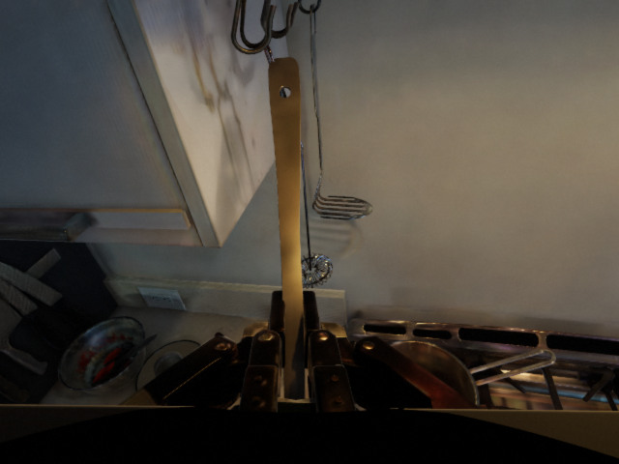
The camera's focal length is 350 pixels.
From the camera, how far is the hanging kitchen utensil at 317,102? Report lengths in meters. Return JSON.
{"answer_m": 0.444}
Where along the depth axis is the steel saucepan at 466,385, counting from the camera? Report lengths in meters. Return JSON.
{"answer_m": 0.588}
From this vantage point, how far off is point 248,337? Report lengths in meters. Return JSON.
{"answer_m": 0.157}
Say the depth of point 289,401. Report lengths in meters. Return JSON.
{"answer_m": 0.121}
